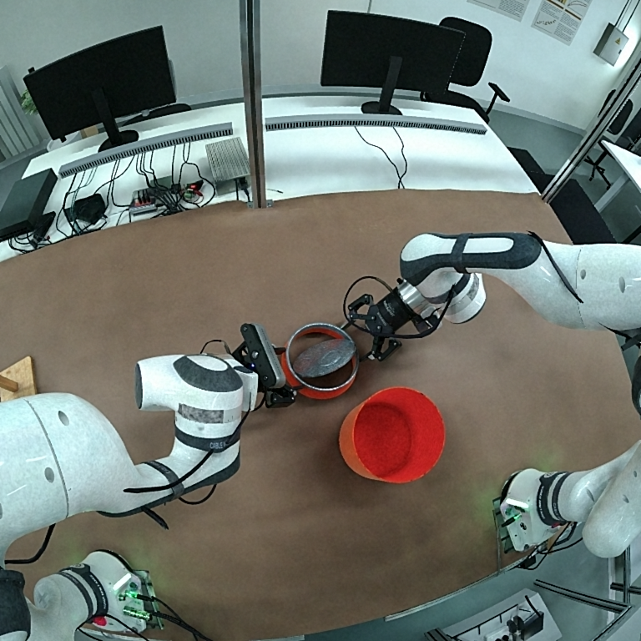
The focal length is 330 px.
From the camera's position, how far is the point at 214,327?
0.785m

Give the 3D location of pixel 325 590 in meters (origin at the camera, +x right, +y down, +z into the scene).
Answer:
(0.010, 0.602, 0.552)

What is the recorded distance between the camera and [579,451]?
2.346ft

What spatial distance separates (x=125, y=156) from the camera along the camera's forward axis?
1044 mm

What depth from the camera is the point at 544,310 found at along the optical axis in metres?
0.351

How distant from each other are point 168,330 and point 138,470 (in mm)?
513

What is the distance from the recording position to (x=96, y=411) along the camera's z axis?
233 mm

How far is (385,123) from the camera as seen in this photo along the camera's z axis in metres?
1.207

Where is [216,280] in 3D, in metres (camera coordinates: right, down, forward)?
(-0.278, -0.108, 0.839)

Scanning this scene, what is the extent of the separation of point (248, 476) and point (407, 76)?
157.9 cm

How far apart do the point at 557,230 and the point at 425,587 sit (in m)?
1.348

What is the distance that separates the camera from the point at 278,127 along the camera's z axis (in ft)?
3.741

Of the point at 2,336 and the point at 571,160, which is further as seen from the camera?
the point at 571,160

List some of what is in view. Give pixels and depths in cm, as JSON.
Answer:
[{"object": "large orange can", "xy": [375, 427], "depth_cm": 71.2}]

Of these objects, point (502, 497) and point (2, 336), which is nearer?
point (502, 497)

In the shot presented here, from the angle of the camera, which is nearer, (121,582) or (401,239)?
(121,582)

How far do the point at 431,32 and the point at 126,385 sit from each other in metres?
1.641

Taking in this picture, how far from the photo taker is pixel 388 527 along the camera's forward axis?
624 mm
